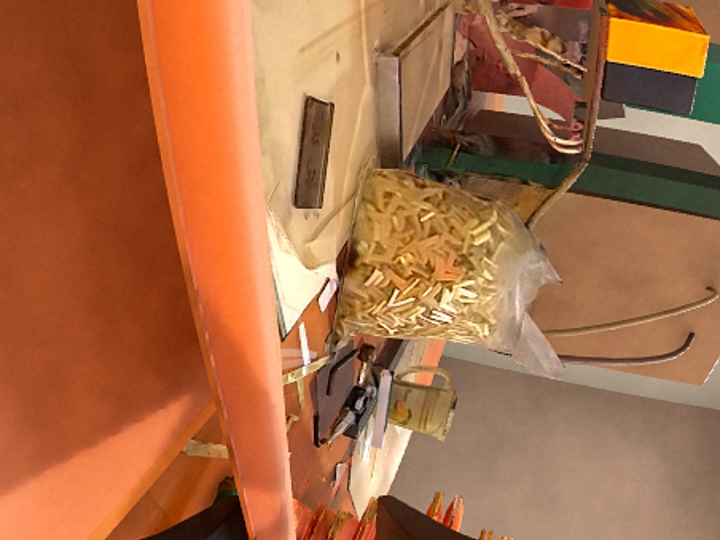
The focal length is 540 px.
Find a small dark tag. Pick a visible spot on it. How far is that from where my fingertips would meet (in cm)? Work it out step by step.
Where the fingertips would meet: at (310, 524), depth ≈ 9.6 cm
Small dark tag: at (314, 126), depth ≈ 37.2 cm
Ahead = object depth − fingertip depth = 37.2 − 9.6 = 27.6 cm
Right of the fingertips ≈ 0.1 cm
Down from the fingertips ≈ -13.0 cm
Distance = √(ahead² + right² + down²) = √(27.6² + 0.1² + (-13.0)²) = 30.5 cm
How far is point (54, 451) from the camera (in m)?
0.193
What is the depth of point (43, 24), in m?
0.157
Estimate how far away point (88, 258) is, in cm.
19.8
